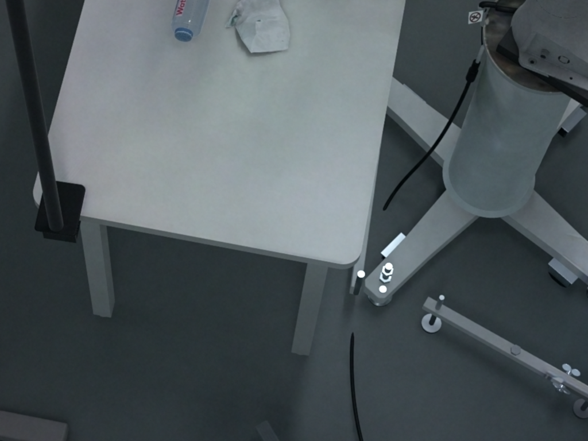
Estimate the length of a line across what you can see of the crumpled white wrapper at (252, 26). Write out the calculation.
True size ~ 11.9 cm
Opposite edges: (225, 26), (288, 26)
Size in pixels = 288 - 225 = 63 px
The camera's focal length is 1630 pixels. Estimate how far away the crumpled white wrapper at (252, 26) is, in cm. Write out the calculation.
Distance from the camera = focal length * true size / size in pixels = 1630 * 11.9 / 63 = 307.9 cm
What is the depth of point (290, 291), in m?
3.638
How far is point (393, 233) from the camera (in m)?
3.710
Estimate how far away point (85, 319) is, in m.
3.583
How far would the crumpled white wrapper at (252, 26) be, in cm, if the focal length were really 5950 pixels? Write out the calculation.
Distance from the camera = focal length * true size / size in pixels = 5950 * 11.9 / 63 = 1123.9 cm
